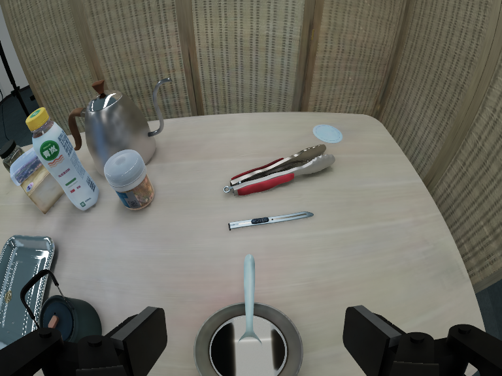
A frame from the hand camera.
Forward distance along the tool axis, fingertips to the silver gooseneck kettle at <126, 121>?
26.0 cm from the fingertips.
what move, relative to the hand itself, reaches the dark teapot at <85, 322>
Move 22.4 cm left, 9.9 cm down and 13.2 cm forward.
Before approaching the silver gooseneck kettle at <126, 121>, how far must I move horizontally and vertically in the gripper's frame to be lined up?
The alignment correction needed for the silver gooseneck kettle at <126, 121> in the end effector's frame is 23.9 cm left and 22.6 cm up.
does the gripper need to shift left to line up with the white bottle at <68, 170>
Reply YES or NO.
YES
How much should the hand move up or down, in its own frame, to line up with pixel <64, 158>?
The gripper's vertical error to pixel <64, 158>, expressed in its own frame, is 13.8 cm up.
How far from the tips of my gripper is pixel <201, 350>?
roughly 17.7 cm
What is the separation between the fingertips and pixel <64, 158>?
My estimate: 38.2 cm.
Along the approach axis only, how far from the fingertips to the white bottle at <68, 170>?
Roughly 19.9 cm ahead of the tips.
